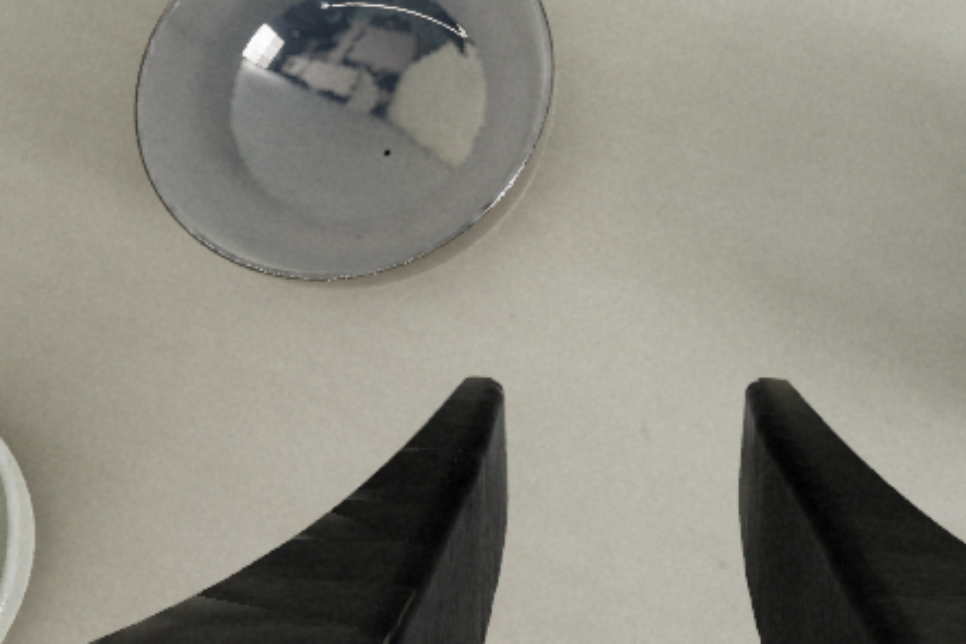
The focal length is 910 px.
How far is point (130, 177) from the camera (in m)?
0.374
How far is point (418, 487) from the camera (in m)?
0.092
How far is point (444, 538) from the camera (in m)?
0.084
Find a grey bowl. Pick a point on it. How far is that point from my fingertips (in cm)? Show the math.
Where the fingertips would meet: at (628, 441), depth ≈ 12.5 cm
Grey bowl: at (342, 20), depth ≈ 36.1 cm
Forward = object depth - fingertip depth = 36.1 - 12.5 = 23.6 cm
Right of the fingertips ≈ -10.4 cm
Down from the fingertips ≈ -10.6 cm
Straight-line distance = √(forward² + right² + down²) = √(23.6² + (-10.4)² + (-10.6)²) = 27.9 cm
